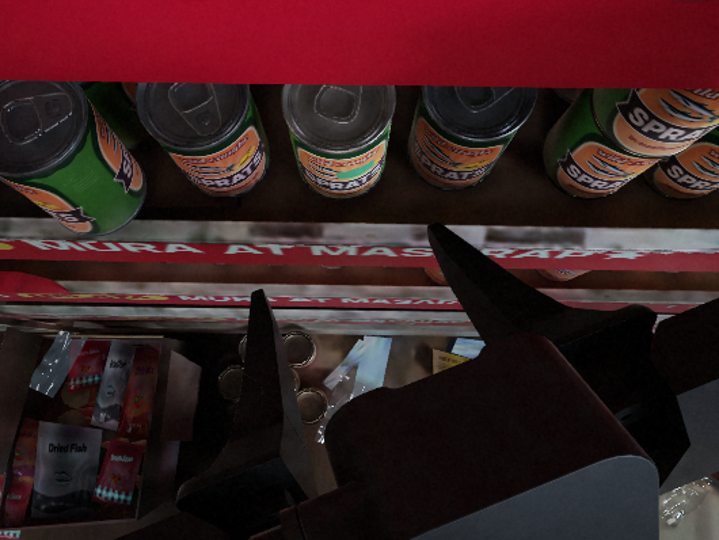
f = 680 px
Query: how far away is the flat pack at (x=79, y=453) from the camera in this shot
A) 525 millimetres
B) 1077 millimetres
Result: B
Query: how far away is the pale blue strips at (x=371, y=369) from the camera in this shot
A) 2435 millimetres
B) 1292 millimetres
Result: B
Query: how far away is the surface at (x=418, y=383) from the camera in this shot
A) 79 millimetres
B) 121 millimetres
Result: B
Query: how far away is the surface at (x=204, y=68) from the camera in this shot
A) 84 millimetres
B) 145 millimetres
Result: B
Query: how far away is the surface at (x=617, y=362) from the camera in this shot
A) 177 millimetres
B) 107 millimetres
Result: A
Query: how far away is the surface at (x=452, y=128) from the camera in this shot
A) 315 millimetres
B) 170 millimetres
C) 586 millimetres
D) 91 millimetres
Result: A
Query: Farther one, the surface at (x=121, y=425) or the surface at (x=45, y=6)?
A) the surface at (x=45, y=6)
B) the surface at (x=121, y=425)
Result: B
